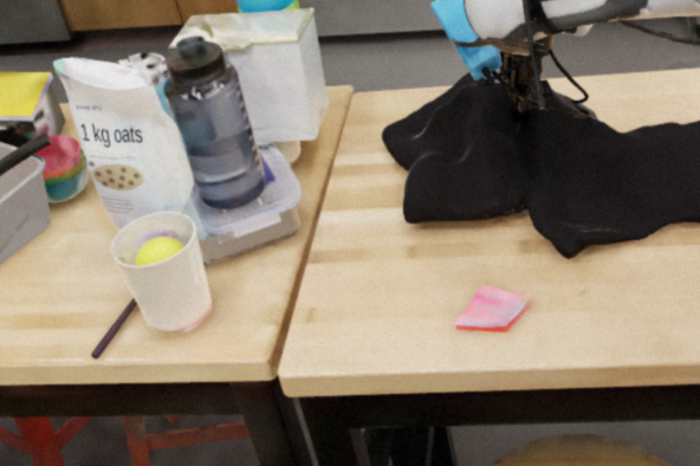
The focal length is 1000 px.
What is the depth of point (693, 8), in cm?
85.3
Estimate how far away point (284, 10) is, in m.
1.422
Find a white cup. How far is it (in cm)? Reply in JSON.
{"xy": [173, 308], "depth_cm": 116.3}
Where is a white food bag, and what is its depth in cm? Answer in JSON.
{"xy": [129, 125], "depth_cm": 117.2}
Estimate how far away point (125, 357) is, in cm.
117.2
